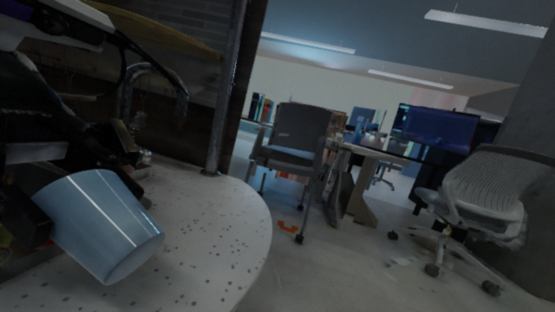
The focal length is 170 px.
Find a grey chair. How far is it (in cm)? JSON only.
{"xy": [286, 153], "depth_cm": 109.9}
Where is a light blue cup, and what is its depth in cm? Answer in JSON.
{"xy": [87, 229], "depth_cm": 10.2}
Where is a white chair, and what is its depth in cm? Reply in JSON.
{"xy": [476, 202], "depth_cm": 113.0}
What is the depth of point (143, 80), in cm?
38.8
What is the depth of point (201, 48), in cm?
29.3
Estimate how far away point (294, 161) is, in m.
1.07
